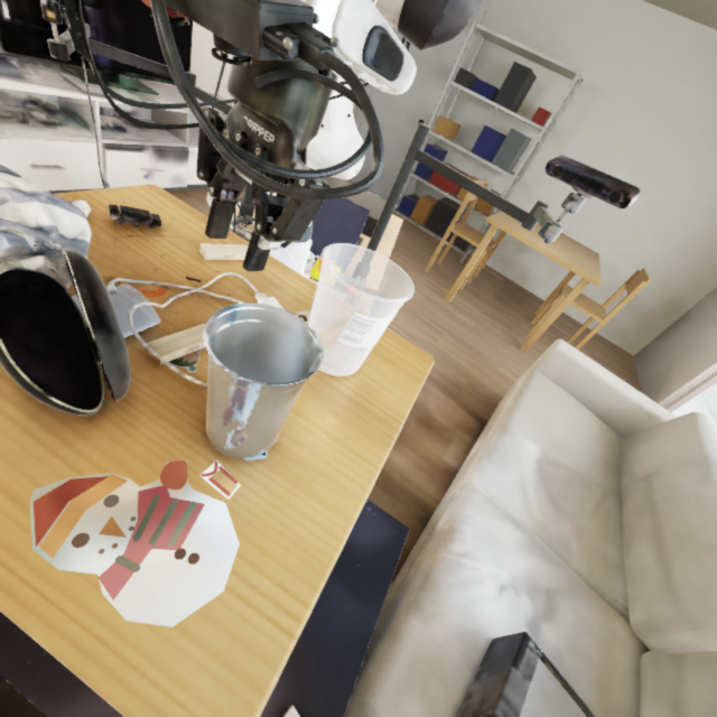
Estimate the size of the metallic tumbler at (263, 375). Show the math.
Real size: about 13.6 cm
Endpoints: (261, 303), (267, 450)
Size in pixels = sqrt((267 - 261)^2 + (450 - 303)^2) = 147 px
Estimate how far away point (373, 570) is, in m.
0.831
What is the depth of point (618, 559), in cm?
121.8
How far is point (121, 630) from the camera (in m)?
0.222
